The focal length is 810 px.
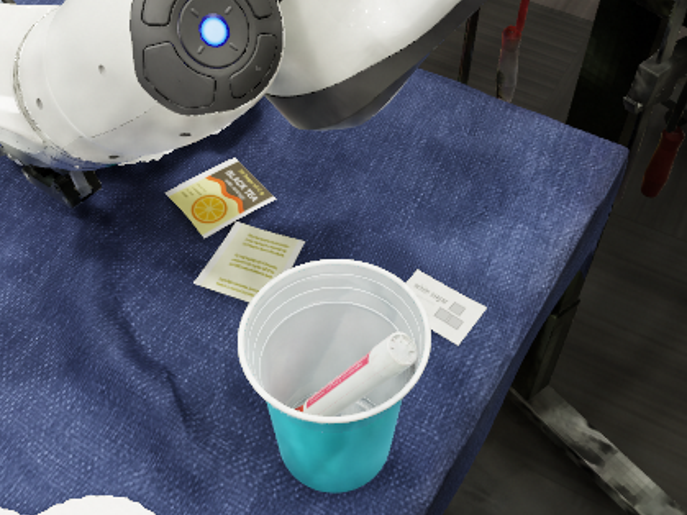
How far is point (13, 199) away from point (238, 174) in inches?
6.71

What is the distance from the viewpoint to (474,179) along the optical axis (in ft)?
2.10

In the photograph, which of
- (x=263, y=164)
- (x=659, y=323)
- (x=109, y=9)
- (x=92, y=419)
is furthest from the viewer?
(x=659, y=323)

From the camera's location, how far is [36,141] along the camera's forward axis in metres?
0.44

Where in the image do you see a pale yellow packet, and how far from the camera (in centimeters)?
(251, 268), 57.8 centimeters

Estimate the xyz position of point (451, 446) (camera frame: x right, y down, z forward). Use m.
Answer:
(0.066, 0.116, 0.495)

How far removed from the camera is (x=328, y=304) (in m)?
0.45

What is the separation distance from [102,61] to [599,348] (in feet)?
4.07

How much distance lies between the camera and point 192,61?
34.2 centimetres

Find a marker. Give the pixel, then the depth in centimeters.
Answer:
[377,369], 41.1 centimeters

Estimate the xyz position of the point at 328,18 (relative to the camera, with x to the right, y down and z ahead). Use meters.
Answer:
(-0.008, -0.124, 0.423)

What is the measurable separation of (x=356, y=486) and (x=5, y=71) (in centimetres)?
29.8

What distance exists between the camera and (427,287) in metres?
0.57

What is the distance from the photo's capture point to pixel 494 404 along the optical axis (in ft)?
1.78

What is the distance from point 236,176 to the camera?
63.7 cm

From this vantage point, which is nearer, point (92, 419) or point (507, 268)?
point (92, 419)

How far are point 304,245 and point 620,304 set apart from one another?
3.434 feet

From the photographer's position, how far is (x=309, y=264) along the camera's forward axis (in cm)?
43.4

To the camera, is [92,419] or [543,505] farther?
[543,505]
